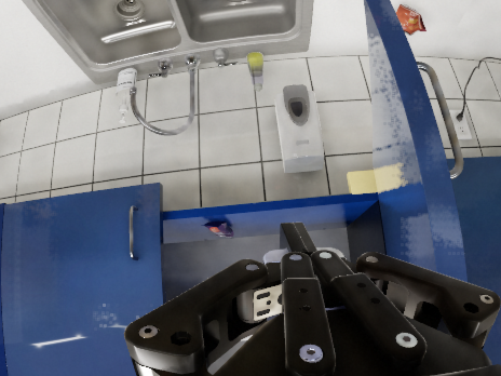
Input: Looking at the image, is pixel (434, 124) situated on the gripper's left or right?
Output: To bring the tool in line with pixel (434, 124), nudge it right.
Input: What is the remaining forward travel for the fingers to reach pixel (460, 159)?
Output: The approach depth from the fingertips to pixel (460, 159) is about 4.8 centimetres.
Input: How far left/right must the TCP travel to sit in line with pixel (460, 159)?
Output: The lateral offset of pixel (460, 159) from the gripper fingertips is 14.2 centimetres right.
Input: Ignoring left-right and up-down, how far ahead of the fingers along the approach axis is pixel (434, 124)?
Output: Counting only the direction the gripper points, pixel (434, 124) is ahead of the jaw tips by 2.4 centimetres.
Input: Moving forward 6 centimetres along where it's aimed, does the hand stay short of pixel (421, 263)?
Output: No.
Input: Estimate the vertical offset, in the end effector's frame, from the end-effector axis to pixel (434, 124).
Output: For the arm to point straight at pixel (434, 124), its up/down shift in the gripper's frame is 6.3 centimetres up.
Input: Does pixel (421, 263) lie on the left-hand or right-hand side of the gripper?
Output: To grasp pixel (421, 263), the jaws have to slide right.
